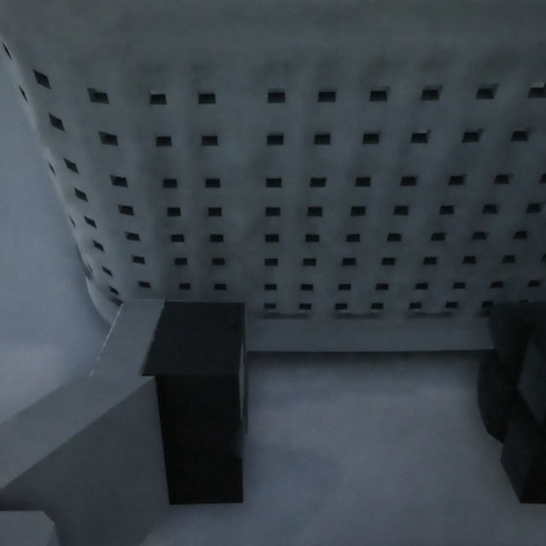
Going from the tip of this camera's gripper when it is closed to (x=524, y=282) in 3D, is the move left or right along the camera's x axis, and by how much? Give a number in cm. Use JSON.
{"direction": "right", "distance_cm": 2.1}

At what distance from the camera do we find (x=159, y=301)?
0.230ft

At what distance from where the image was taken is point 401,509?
0.299 feet

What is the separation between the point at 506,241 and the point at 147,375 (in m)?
0.044

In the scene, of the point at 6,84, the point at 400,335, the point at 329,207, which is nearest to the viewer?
the point at 329,207

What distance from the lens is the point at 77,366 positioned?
10.3 cm

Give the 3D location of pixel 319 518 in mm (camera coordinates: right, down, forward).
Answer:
(7, 37, 91)

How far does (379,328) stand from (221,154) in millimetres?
40

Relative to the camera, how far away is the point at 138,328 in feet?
0.212

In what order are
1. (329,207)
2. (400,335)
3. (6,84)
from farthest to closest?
(6,84), (400,335), (329,207)

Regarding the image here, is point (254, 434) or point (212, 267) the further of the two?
point (254, 434)

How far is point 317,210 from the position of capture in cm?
6.7

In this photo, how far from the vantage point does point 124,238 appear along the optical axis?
0.071 metres

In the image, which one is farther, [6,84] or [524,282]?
[6,84]

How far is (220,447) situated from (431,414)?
48mm

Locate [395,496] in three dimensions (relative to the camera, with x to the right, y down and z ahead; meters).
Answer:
(0.019, 0.035, 0.092)

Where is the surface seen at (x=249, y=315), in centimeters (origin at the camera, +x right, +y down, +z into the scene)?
(-0.3, 0.6, 8.4)

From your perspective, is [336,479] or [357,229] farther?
[336,479]

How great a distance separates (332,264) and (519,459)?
0.100ft

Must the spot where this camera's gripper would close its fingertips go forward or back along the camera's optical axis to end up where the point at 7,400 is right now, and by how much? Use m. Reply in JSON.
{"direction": "forward", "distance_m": 0.022}

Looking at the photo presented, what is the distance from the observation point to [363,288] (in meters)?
0.078

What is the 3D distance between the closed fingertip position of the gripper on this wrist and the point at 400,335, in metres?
0.012

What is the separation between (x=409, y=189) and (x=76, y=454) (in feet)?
0.134

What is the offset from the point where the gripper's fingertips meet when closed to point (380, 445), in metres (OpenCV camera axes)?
(0.005, 0.019, 0.017)

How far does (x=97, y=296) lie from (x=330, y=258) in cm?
3.8

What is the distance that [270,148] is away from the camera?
5.8 cm

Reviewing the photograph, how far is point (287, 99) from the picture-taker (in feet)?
0.172
